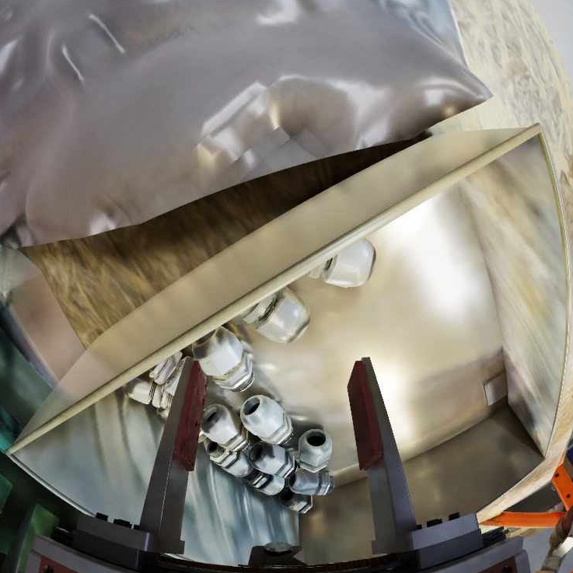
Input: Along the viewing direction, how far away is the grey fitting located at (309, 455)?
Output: ~217 mm.
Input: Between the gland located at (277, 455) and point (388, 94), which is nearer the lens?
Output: Point (388, 94).
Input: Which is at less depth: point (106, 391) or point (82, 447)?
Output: Point (106, 391).
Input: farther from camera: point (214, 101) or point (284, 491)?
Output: Point (284, 491).
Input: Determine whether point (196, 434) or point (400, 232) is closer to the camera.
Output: Point (196, 434).
